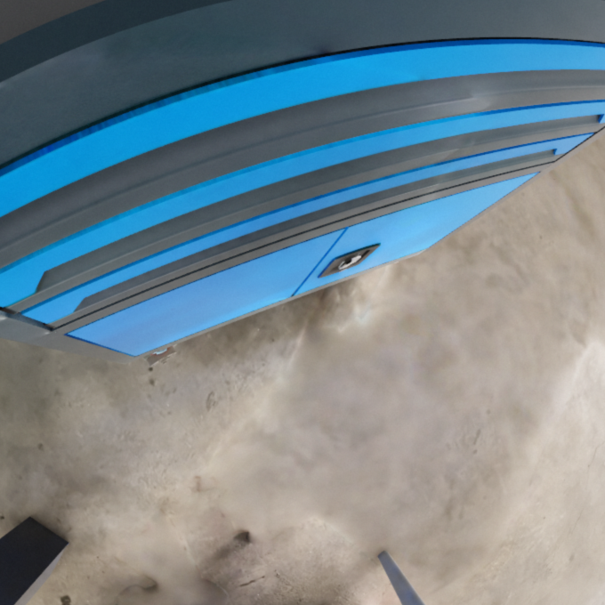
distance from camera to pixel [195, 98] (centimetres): 18.2
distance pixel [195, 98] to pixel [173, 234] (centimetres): 16.4
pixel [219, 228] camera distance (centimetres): 36.5
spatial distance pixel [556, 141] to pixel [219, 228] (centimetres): 43.4
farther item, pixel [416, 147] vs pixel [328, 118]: pixel [416, 147]
